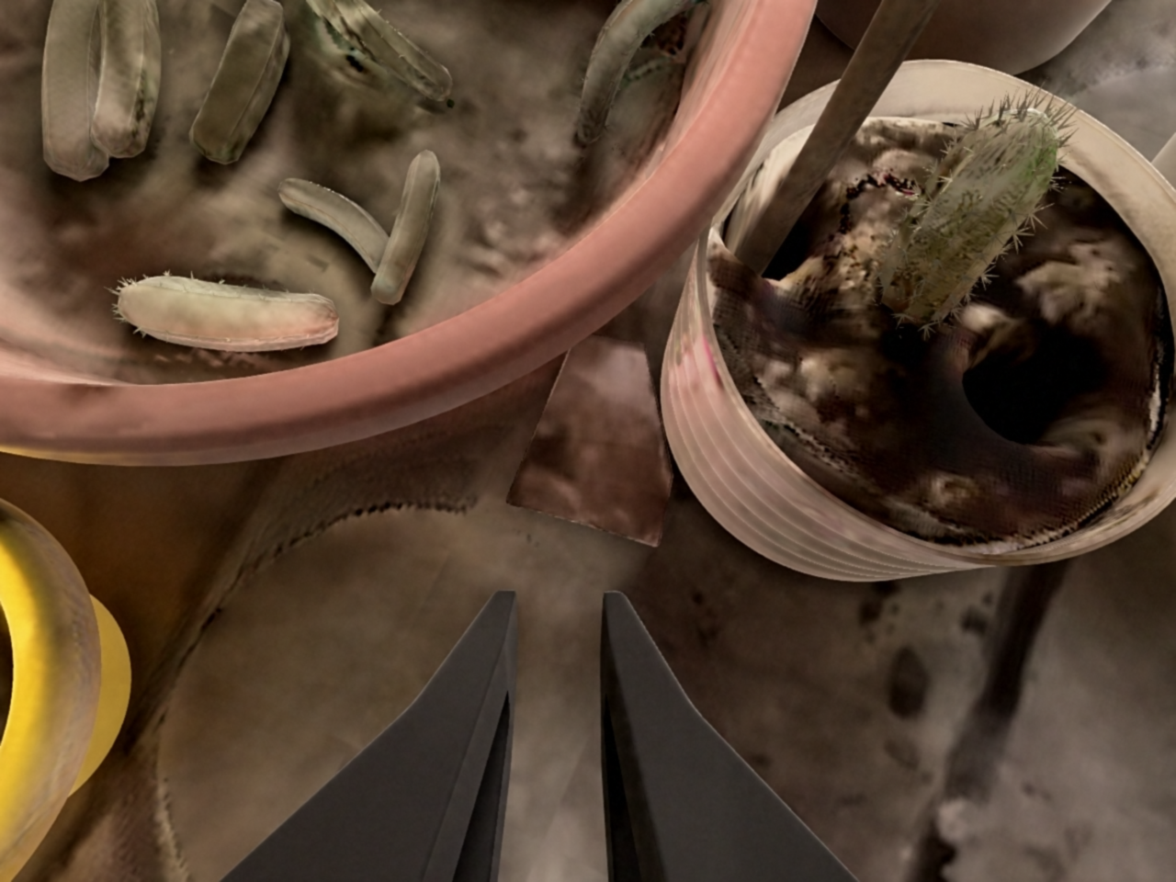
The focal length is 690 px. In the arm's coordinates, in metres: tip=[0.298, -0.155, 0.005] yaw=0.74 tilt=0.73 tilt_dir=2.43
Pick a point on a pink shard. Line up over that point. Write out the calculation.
Pink shard: at (572, 460)
Spot straight below the gripper: (583, 605)
Error right in the picture ≈ -0.004 m
Error up in the picture ≈ 0.033 m
Picture right, in the arm's axes = (cos(yaw), sin(yaw)) = (cos(0.74), sin(0.74)) = (0.738, 0.674)
Picture up, in the arm's axes = (-sin(yaw), cos(yaw)) = (-0.674, 0.738)
Move = error right × picture right + error up × picture up = -0.004 × (0.738, 0.674) + 0.033 × (-0.674, 0.738) = (-0.025, 0.022) m
New position = tip + move = (0.298, -0.155) + (-0.025, 0.022) = (0.273, -0.133) m
Distance to move = √((-0.025)² + 0.022²) = 0.033 m
Lined up already (within 0.02 m)? 0.033 ≥ 0.02, so no
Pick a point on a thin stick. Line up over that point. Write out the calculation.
Thin stick: at (844, 119)
Spot straight below the gripper: (583, 605)
Error right in the picture ≈ 0.037 m
Error up in the picture ≈ 0.061 m
Picture right, in the arm's axes = (cos(yaw), sin(yaw)) = (cos(0.74), sin(0.74)) = (0.738, 0.674)
Picture up, in the arm's axes = (-sin(yaw), cos(yaw)) = (-0.674, 0.738)
Move = error right × picture right + error up × picture up = 0.037 × (0.738, 0.674) + 0.061 × (-0.674, 0.738) = (-0.014, 0.070) m
New position = tip + move = (0.298, -0.155) + (-0.014, 0.070) = (0.284, -0.085) m
Distance to move = √((-0.014)² + 0.070²) = 0.071 m
Lined up already (within 0.02 m)? 0.071 ≥ 0.02, so no
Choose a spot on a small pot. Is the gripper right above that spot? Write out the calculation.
Small pot: at (853, 307)
Spot straight below the gripper: (583, 605)
Error right in the picture ≈ 0.049 m
Error up in the picture ≈ 0.054 m
Picture right, in the arm's axes = (cos(yaw), sin(yaw)) = (cos(0.74), sin(0.74)) = (0.738, 0.674)
Picture up, in the arm's axes = (-sin(yaw), cos(yaw)) = (-0.674, 0.738)
Move = error right × picture right + error up × picture up = 0.049 × (0.738, 0.674) + 0.054 × (-0.674, 0.738) = (0.000, 0.073) m
New position = tip + move = (0.298, -0.155) + (0.000, 0.073) = (0.298, -0.082) m
Distance to move = √(0.000² + 0.073²) = 0.073 m
Lined up (within 0.02 m)? 0.073 ≥ 0.02, so no
